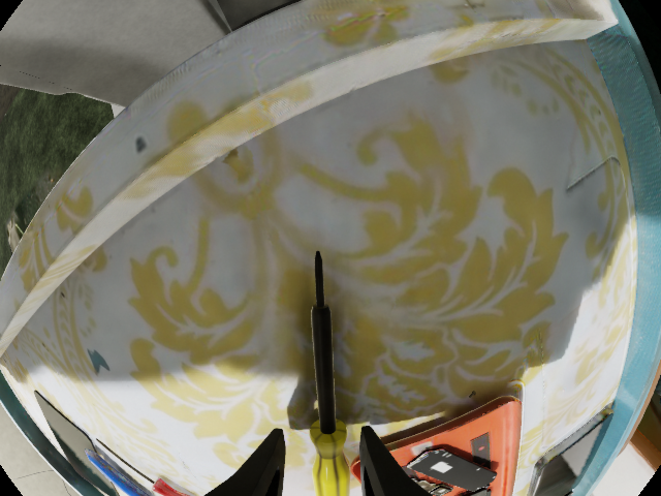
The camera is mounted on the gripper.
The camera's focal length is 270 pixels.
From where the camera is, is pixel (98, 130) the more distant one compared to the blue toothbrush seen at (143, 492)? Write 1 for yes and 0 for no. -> 1
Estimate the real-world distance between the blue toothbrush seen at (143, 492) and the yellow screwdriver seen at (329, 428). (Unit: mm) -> 208 millimeters
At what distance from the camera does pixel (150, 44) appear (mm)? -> 172 millimeters
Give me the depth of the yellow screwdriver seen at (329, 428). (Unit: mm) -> 80 millimeters
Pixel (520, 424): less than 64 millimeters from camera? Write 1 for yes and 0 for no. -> 0
